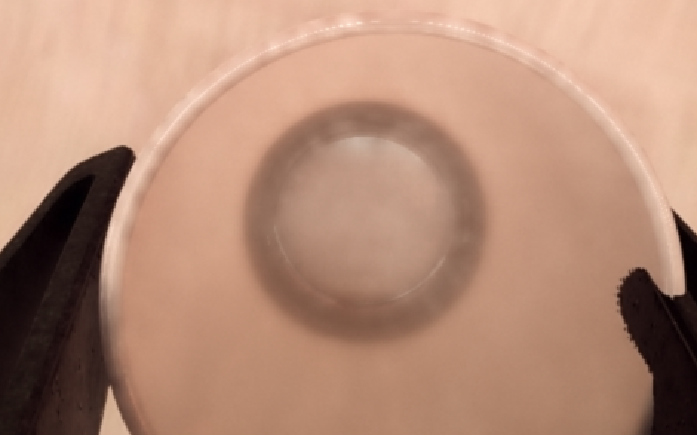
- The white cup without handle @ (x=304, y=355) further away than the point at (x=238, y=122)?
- Yes.
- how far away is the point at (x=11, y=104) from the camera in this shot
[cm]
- The camera is 21 cm from the point at (x=11, y=104).
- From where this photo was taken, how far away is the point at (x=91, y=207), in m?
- Its depth is about 0.10 m.
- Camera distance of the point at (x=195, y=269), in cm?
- The point at (x=195, y=269) sits about 13 cm away.
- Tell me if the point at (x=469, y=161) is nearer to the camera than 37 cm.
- Yes.
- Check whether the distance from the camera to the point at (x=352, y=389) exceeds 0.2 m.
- No.
